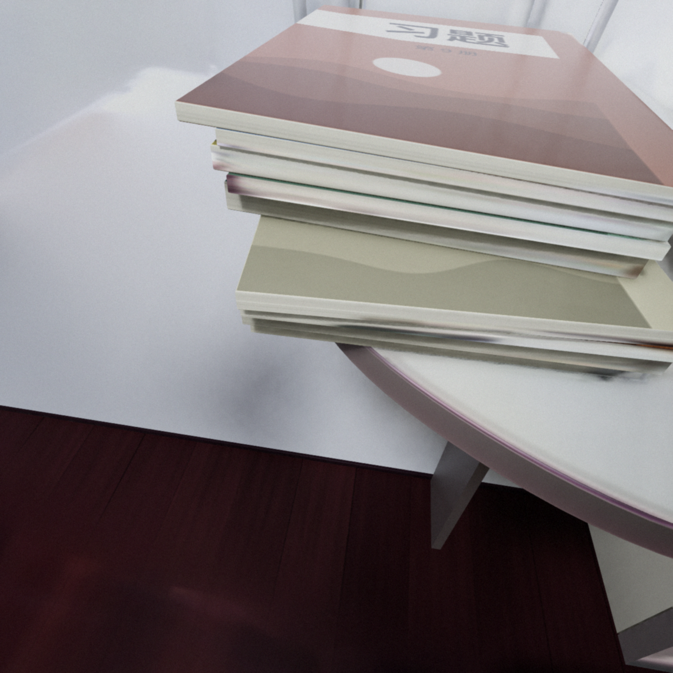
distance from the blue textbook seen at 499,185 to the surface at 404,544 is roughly 0.85 meters
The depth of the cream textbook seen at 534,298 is 0.18 meters.
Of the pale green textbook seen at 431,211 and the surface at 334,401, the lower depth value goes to the pale green textbook seen at 431,211.
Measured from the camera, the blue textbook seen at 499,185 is 0.17 meters away.
